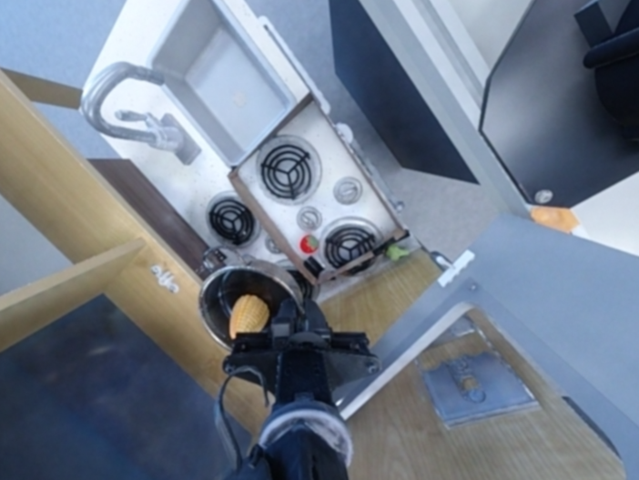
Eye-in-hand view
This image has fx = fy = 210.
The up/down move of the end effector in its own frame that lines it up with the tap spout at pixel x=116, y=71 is 255mm up.
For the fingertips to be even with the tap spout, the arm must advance 102mm.
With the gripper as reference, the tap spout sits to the left.
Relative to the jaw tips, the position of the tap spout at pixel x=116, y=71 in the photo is higher.
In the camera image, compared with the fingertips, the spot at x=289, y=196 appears higher.
